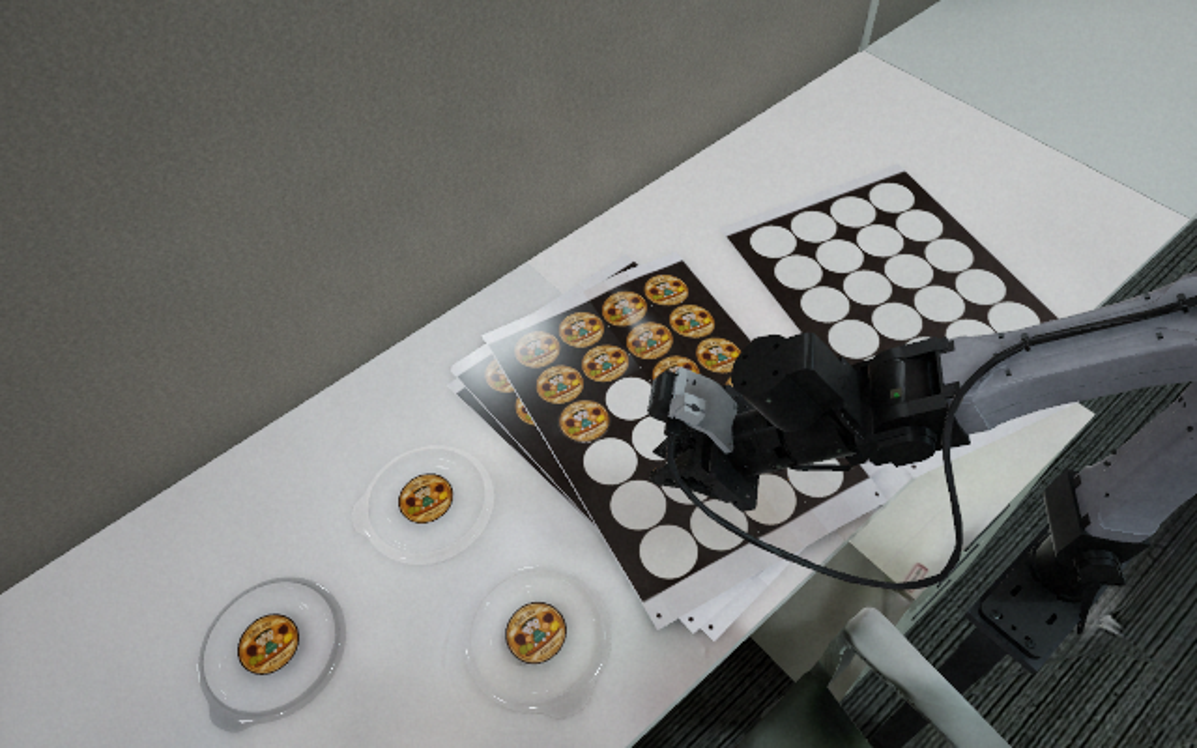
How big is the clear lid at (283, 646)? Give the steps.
True size ≈ 15.3 cm
Edges: (198, 673), (345, 627)
Size in pixels = sqrt((345 - 198)^2 + (673 - 627)^2) = 154 px
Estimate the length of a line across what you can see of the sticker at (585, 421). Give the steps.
True size ≈ 6.4 cm
Edges: (557, 421), (609, 421)
Size in pixels = 609 - 557 = 52 px
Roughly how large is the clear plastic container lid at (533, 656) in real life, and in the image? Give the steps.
True size ≈ 15.0 cm
Edges: (522, 712), (551, 566)
Size in pixels = sqrt((551 - 522)^2 + (712 - 566)^2) = 149 px
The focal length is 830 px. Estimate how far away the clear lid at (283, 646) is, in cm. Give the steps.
Distance = focal length * true size / size in pixels = 830 * 15.3 / 154 = 82.5 cm
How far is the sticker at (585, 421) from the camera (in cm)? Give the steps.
Distance = focal length * true size / size in pixels = 830 * 6.4 / 52 = 102.2 cm
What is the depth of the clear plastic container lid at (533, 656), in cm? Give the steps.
Distance = focal length * true size / size in pixels = 830 * 15.0 / 149 = 83.6 cm
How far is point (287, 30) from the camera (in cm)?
74.7
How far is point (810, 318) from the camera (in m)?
1.100
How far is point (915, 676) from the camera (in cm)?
89.1
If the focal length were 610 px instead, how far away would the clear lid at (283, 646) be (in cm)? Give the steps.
Distance = focal length * true size / size in pixels = 610 * 15.3 / 154 = 60.6 cm
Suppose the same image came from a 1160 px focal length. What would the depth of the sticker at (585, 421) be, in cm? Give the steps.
Distance = focal length * true size / size in pixels = 1160 * 6.4 / 52 = 142.8 cm
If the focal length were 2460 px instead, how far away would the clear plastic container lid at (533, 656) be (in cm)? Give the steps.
Distance = focal length * true size / size in pixels = 2460 * 15.0 / 149 = 247.7 cm
